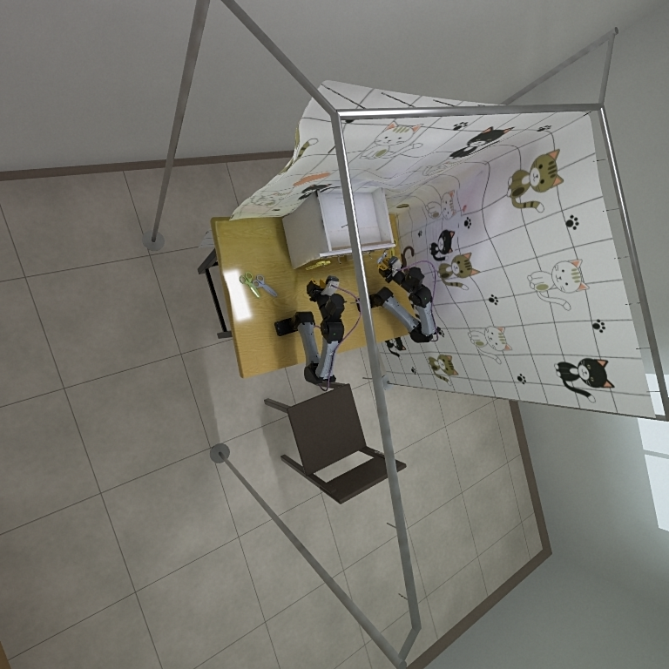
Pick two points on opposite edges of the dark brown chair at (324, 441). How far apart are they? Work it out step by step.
Actual span ~ 58.1 cm
Edge pixels: (305, 400), (352, 498)
Span in the image = sqrt((352 - 305)**2 + (498 - 400)**2) = 109 px
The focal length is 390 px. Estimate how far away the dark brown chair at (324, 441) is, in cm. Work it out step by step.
Distance = focal length * actual span / span in the image = 390 * 58.1 / 109 = 207.9 cm
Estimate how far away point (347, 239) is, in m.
1.654
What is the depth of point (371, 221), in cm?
171.5
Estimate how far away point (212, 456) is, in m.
2.383
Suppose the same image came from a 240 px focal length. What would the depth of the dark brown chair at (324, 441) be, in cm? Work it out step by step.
Distance = focal length * actual span / span in the image = 240 * 58.1 / 109 = 127.9 cm
